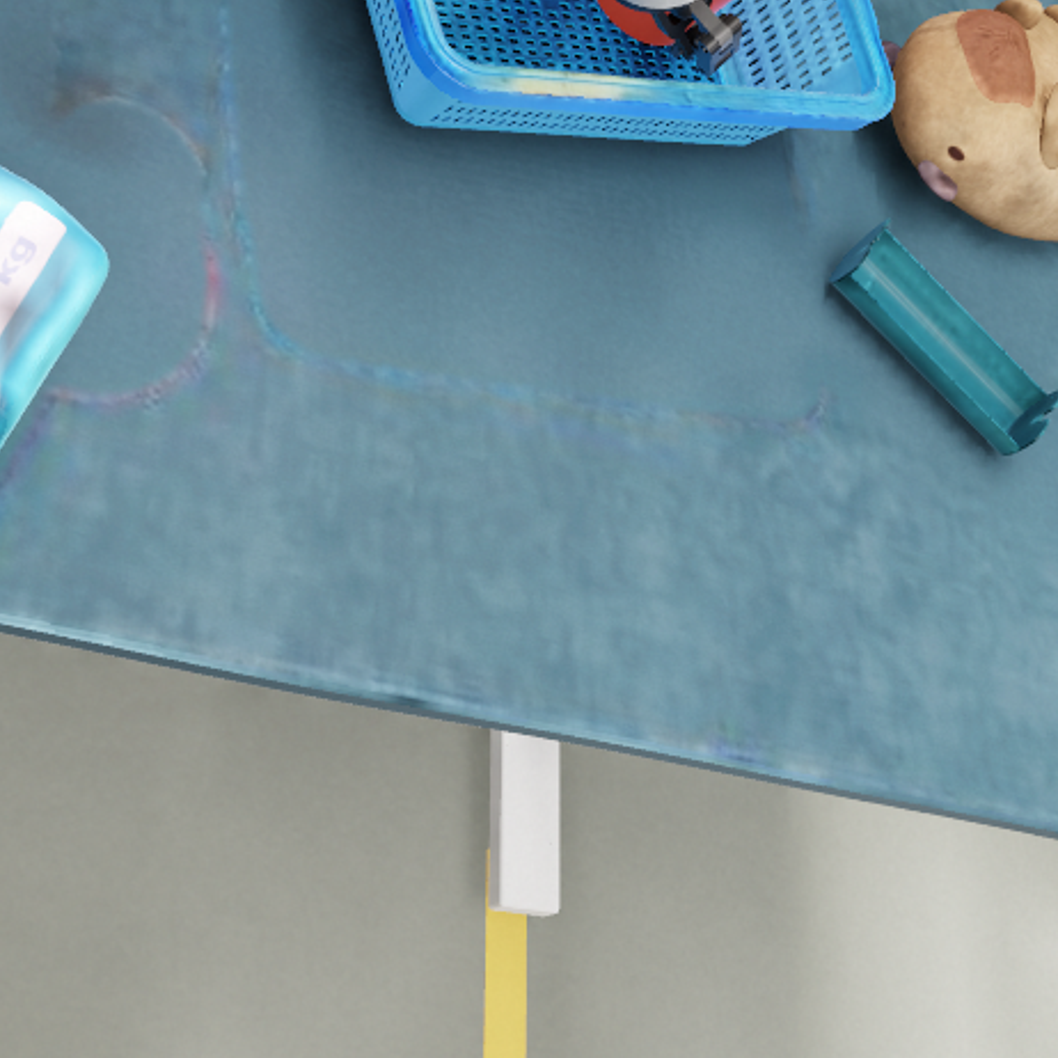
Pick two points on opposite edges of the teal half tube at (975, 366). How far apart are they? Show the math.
Real size ≈ 17.8 cm
Edge pixels: (854, 245), (1043, 434)
Size in pixels = sqrt((1043 - 854)^2 + (434 - 245)^2) = 267 px
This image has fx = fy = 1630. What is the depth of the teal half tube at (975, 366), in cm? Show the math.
Depth = focal length * real size / size in pixels = 1630 * 17.8 / 267 = 108.7 cm
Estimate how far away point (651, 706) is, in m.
0.93
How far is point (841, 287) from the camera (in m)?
1.08
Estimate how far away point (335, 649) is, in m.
0.85
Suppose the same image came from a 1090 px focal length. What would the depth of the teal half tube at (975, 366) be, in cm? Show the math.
Depth = focal length * real size / size in pixels = 1090 * 17.8 / 267 = 72.7 cm
